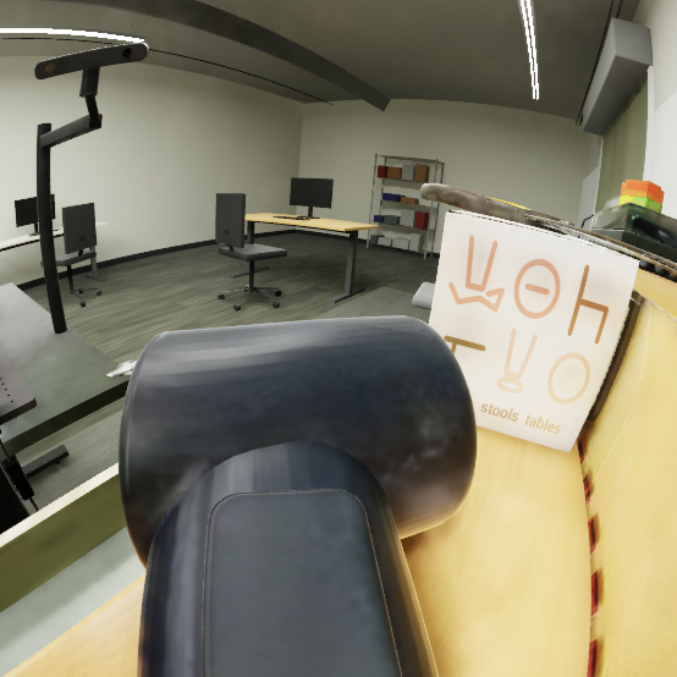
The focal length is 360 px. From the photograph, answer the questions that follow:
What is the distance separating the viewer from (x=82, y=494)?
0.262 m

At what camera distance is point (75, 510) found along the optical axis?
252mm

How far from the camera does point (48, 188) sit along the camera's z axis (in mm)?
500

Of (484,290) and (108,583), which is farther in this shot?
(108,583)

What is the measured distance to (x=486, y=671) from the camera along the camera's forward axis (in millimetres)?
55

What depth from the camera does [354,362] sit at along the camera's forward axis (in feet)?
0.241

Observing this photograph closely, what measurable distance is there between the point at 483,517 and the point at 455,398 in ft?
0.200

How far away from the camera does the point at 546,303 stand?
12.3 centimetres

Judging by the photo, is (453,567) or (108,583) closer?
(453,567)

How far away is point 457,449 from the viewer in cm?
7.2

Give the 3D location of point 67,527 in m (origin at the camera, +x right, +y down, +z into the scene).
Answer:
(-0.268, 0.183, 0.244)

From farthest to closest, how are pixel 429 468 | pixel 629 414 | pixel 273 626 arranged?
pixel 629 414, pixel 429 468, pixel 273 626

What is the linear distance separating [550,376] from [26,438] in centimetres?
56.2

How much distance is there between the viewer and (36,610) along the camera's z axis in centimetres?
18.2

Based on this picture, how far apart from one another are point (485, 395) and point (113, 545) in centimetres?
39.3

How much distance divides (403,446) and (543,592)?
0.240ft

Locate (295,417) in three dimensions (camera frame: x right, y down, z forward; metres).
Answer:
(-0.008, 0.014, 0.062)
